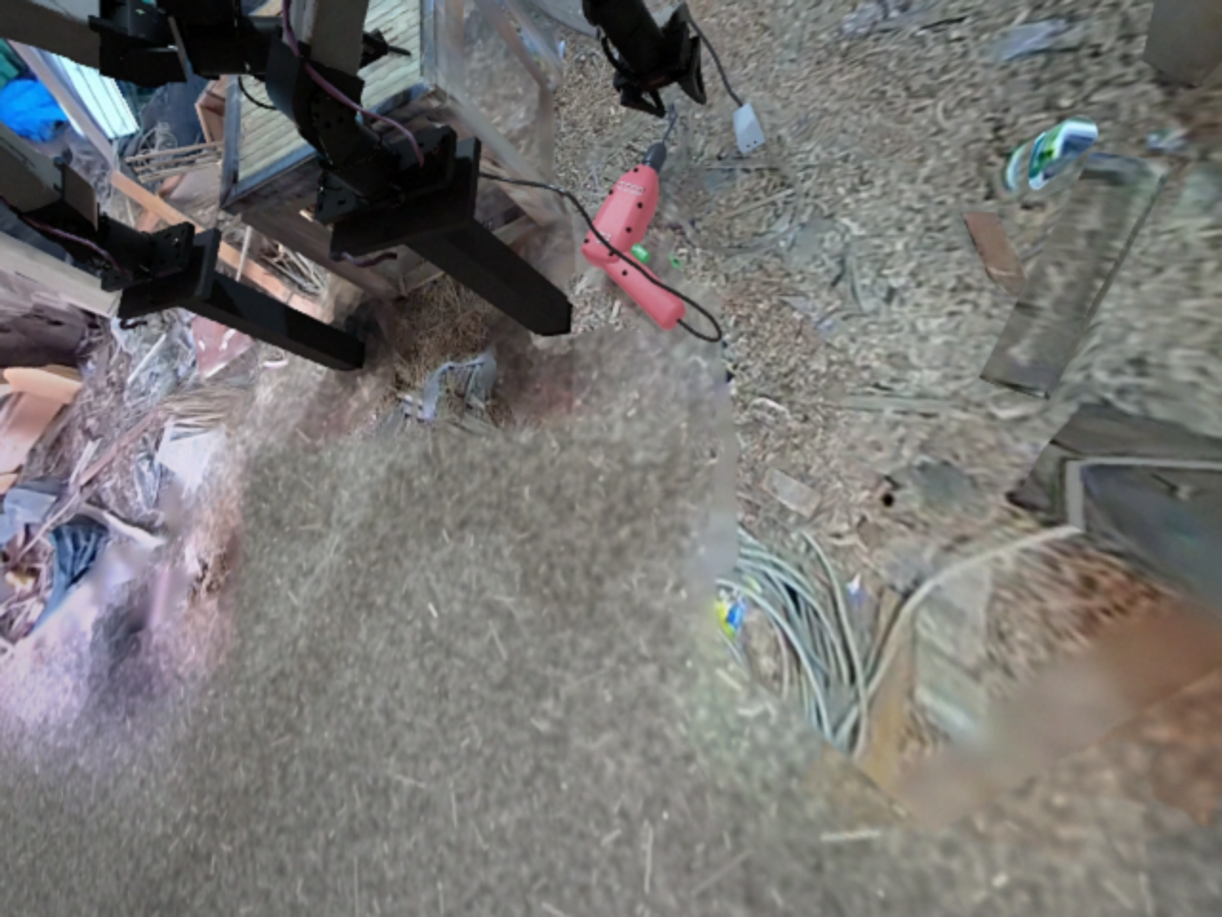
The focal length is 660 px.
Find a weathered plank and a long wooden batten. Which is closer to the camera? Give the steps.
Weathered plank: at (1081, 245), depth ≈ 69.5 cm
Long wooden batten: at (168, 216), depth ≈ 142.6 cm
Depths: 69.5 < 142.6
Closer to the camera: weathered plank
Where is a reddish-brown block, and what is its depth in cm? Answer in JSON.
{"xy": [999, 255], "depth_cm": 75.7}
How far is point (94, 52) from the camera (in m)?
0.68
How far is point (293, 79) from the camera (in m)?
0.61
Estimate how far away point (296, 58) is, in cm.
59.9
